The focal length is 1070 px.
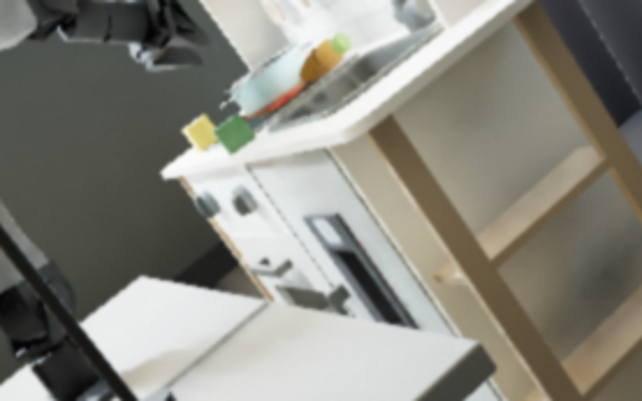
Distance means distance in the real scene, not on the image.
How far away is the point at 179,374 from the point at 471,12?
47.8cm

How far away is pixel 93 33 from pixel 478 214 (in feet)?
1.971

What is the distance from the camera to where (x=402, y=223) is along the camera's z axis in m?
1.082

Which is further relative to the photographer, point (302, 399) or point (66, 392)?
point (66, 392)

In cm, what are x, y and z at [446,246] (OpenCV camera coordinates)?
(11.8, 4.4, 101.0)

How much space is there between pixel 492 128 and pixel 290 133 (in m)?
0.217

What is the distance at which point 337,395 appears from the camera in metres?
0.781

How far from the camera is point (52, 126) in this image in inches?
132.96

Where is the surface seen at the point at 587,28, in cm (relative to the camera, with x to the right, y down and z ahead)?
(57.9, -37.3, 232.0)

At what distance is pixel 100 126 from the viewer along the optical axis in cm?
343.1

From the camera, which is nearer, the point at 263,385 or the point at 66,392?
the point at 263,385

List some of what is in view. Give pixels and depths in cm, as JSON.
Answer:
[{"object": "pot", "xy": [286, 68], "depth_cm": 144.6}]

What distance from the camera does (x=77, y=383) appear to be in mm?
1196

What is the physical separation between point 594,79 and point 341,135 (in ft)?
4.898

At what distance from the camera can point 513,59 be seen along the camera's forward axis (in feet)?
3.720

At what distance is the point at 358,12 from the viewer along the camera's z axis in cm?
143.4

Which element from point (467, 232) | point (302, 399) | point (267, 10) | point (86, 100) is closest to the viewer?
point (302, 399)

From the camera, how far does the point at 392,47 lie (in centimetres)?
127.3
